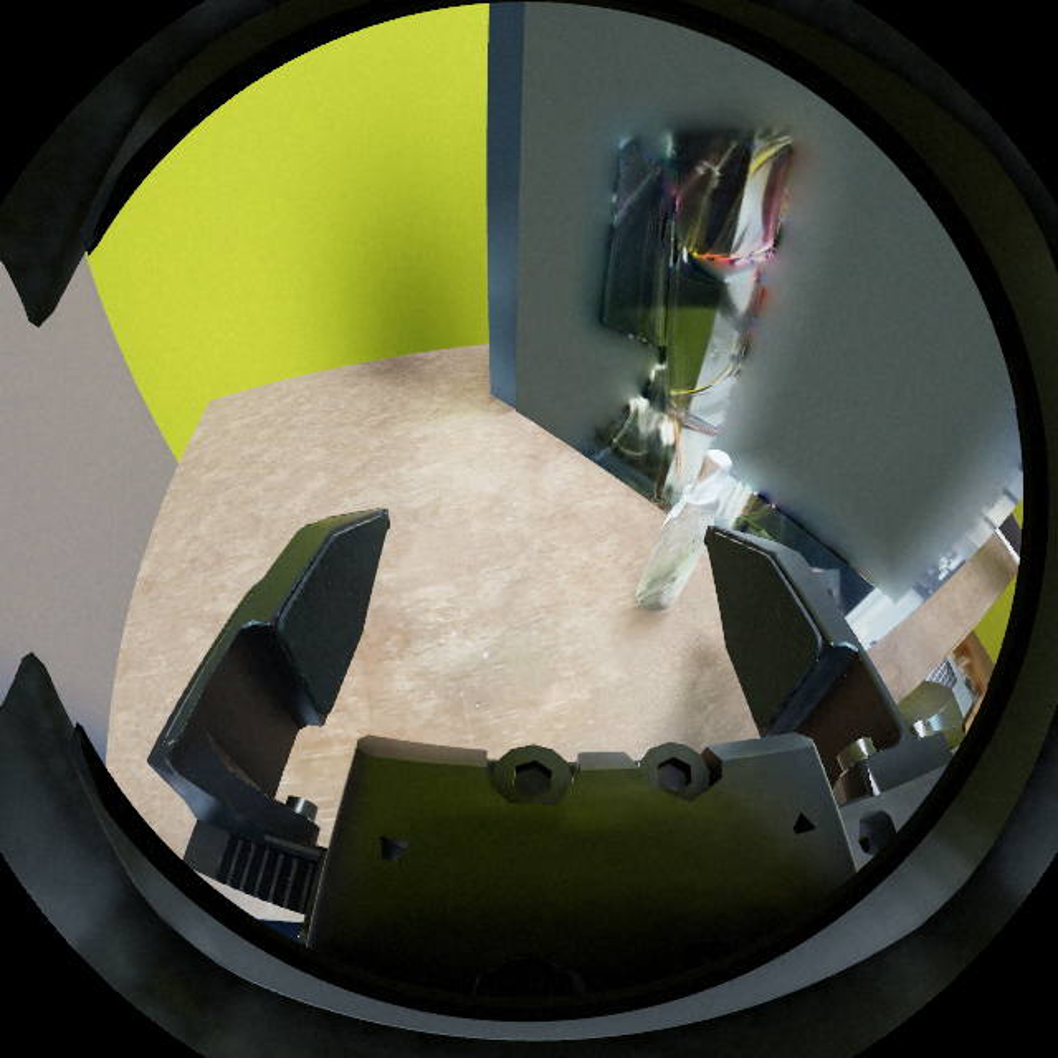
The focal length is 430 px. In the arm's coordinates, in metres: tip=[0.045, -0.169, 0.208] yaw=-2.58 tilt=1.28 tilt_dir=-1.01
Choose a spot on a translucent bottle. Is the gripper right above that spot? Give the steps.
Translucent bottle: at (683, 528)
Where the gripper would land: (529, 713)
Offset right in the image ≈ 0.078 m
Offset up in the image ≈ 0.076 m
Image right, in the arm's axes = (cos(yaw), sin(yaw)) = (cos(-2.58), sin(-2.58)) = (-0.846, -0.533)
Image up, in the arm's axes = (-sin(yaw), cos(yaw)) = (0.533, -0.846)
Move = offset right × image right + offset up × image up = 0.078 × (-0.846, -0.533) + 0.076 × (0.533, -0.846) = (-0.025, -0.106) m
New position = tip + move = (0.045, -0.169) + (-0.025, -0.106) = (0.020, -0.275) m
Distance to move = √((-0.025)² + (-0.106)²) = 0.109 m
Lined up (within 0.02 m)? 0.109 ≥ 0.02, so no
